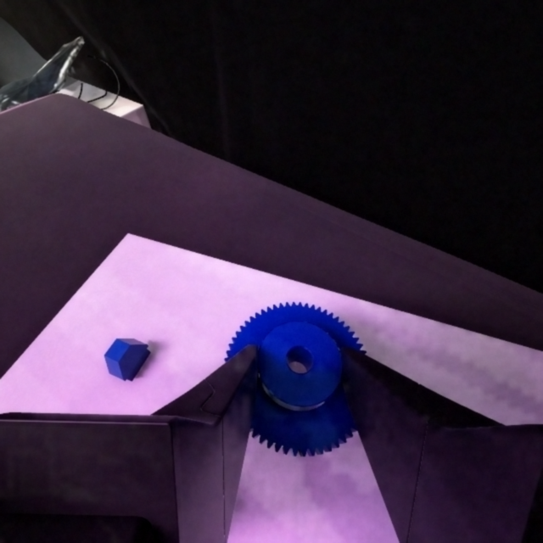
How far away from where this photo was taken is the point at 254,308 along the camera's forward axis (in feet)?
0.596

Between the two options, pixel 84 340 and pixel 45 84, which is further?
pixel 45 84

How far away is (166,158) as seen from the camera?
29.3 cm

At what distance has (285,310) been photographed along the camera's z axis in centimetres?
12.7

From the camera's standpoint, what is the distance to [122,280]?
19.3 centimetres

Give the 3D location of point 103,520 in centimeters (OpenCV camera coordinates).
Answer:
(-2.3, 3.4, 3.6)

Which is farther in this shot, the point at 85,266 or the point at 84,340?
the point at 85,266

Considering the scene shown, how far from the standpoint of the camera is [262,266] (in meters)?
0.210

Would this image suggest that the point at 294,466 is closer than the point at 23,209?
Yes

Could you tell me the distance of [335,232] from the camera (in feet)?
0.764

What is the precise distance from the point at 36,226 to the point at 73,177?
0.229 feet

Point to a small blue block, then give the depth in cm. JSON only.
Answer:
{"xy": [130, 359], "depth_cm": 14.3}

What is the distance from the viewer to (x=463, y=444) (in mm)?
46

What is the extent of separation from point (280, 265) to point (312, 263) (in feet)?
0.085

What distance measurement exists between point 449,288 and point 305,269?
0.361 feet

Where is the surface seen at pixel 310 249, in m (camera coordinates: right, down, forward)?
(0.033, -0.019, 0.221)

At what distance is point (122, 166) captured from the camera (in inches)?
11.11

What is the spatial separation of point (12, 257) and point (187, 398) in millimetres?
241
